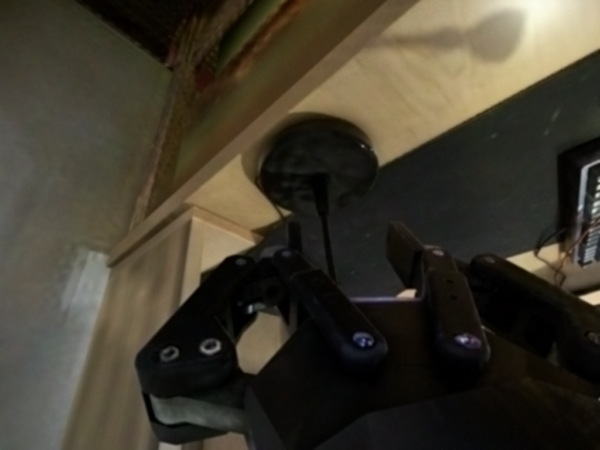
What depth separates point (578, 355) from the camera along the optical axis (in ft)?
0.260

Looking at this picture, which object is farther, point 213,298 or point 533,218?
point 533,218

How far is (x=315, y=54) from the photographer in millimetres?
328

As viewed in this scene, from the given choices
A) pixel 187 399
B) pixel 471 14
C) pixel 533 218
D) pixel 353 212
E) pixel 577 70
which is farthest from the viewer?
pixel 533 218

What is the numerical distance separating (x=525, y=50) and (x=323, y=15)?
0.222m

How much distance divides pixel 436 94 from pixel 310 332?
0.248 m

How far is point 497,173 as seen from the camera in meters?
0.344

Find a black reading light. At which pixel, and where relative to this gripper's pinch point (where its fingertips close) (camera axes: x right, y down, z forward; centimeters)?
(344, 160), offset (1.7, -6.7, 10.4)

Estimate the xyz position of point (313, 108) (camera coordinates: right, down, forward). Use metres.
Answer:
(0.011, -0.101, 0.254)

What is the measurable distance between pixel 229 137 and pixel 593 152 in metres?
0.415

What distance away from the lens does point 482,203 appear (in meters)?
0.395

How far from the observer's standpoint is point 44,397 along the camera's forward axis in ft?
1.293

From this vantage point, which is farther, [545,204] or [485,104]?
[545,204]

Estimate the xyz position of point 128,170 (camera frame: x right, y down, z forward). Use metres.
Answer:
(-0.362, -0.114, 0.620)

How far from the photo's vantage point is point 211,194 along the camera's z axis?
340 millimetres

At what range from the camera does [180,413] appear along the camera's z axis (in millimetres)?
74

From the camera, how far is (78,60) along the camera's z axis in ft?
2.089
